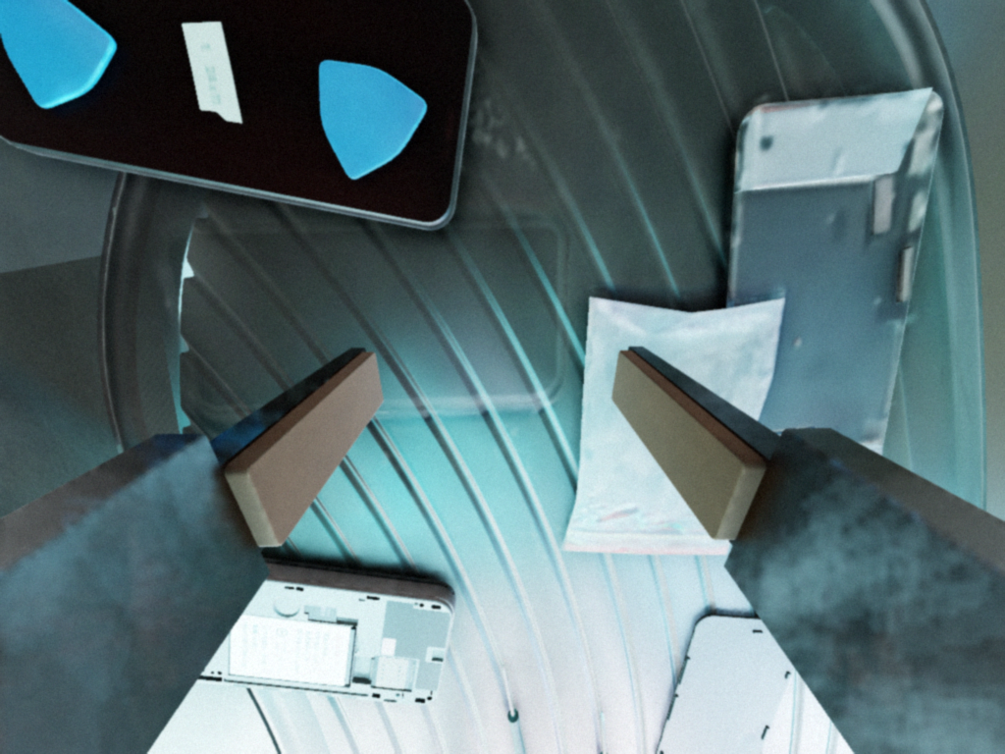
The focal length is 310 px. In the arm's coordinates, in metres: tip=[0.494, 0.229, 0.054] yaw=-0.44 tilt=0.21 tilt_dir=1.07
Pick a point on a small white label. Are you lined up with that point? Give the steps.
Small white label: at (204, 70)
Spot straight below the gripper: (496, 357)
Error right in the picture ≈ -0.085 m
Error up in the picture ≈ 0.086 m
Picture right, in the arm's axes = (cos(yaw), sin(yaw)) = (cos(-0.44), sin(-0.44)) = (0.905, -0.426)
Picture up, in the arm's axes = (-sin(yaw), cos(yaw)) = (0.426, 0.905)
Move = error right × picture right + error up × picture up = -0.085 × (0.905, -0.426) + 0.086 × (0.426, 0.905) = (-0.040, 0.114) m
Goal = tip + move = (0.494, 0.229) + (-0.040, 0.114) = (0.454, 0.343) m
Distance to move = √((-0.040)² + 0.114²) = 0.121 m
Lined up (within 0.02 m)? 0.121 ≥ 0.02, so no
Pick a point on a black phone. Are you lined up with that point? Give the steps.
Black phone: at (125, 120)
Spot straight below the gripper: (496, 357)
Error right in the picture ≈ -0.112 m
Error up in the picture ≈ 0.074 m
Picture right, in the arm's axes = (cos(yaw), sin(yaw)) = (cos(-0.44), sin(-0.44)) = (0.905, -0.426)
Picture up, in the arm's axes = (-sin(yaw), cos(yaw)) = (0.426, 0.905)
Move = error right × picture right + error up × picture up = -0.112 × (0.905, -0.426) + 0.074 × (0.426, 0.905) = (-0.070, 0.115) m
Goal = tip + move = (0.494, 0.229) + (-0.070, 0.115) = (0.424, 0.344) m
Distance to move = √((-0.070)² + 0.115²) = 0.135 m
Lined up (within 0.02 m)? 0.135 ≥ 0.02, so no
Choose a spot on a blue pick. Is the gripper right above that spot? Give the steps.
Blue pick: at (372, 96)
Spot straight below the gripper: (496, 357)
Error right in the picture ≈ -0.037 m
Error up in the picture ≈ 0.080 m
Picture right, in the arm's axes = (cos(yaw), sin(yaw)) = (cos(-0.44), sin(-0.44)) = (0.905, -0.426)
Picture up, in the arm's axes = (-sin(yaw), cos(yaw)) = (0.426, 0.905)
Move = error right × picture right + error up × picture up = -0.037 × (0.905, -0.426) + 0.080 × (0.426, 0.905) = (0.001, 0.088) m
Goal = tip + move = (0.494, 0.229) + (0.001, 0.088) = (0.495, 0.317) m
Distance to move = √(0.001² + 0.088²) = 0.088 m
Lined up (within 0.02 m)? 0.088 ≥ 0.02, so no
